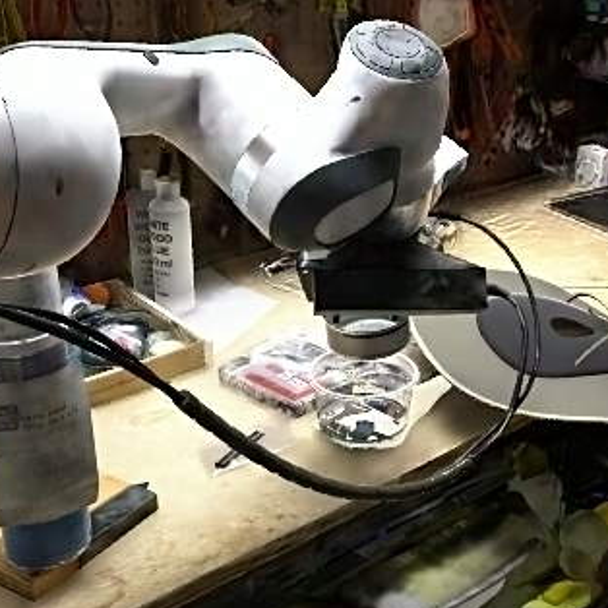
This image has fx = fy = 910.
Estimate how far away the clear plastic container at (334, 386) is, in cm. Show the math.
Real span: about 9.7 cm
Opposite edges: (315, 398), (410, 400)
Span in the image = sqrt((410 - 315)^2 + (400 - 398)^2) = 95 px
Distance = focal length * real span / span in the image = 910 * 9.7 / 95 = 92.9 cm
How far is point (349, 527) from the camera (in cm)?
88.2
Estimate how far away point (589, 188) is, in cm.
180.6
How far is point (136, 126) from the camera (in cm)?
61.1
